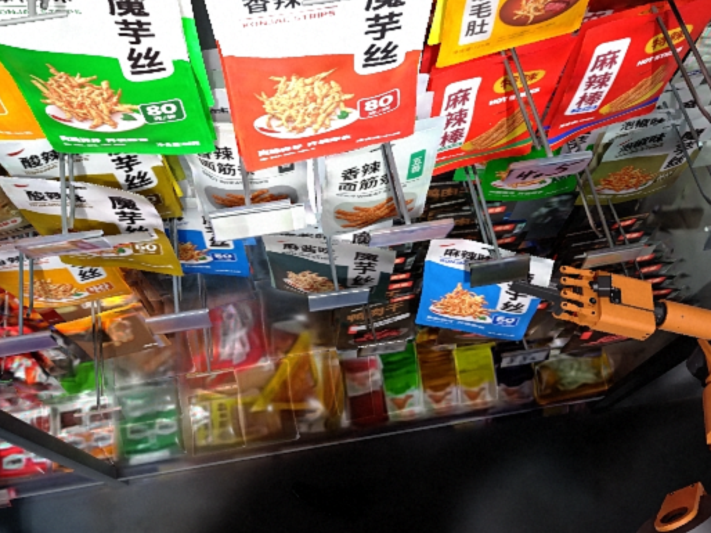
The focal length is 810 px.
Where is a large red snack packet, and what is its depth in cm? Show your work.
Position in the image: (324, 97)
Endpoints: (227, 70), (425, 27)
Span in pixels = √((425 - 227)² + (70 - 27)²) = 203 px
Real span ≈ 16.9 cm
Distance from the camera = focal length · real span / span in pixels = 810 · 16.9 / 203 = 67.4 cm
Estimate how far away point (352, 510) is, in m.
1.951
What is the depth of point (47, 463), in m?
1.896
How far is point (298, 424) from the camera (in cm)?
191.3
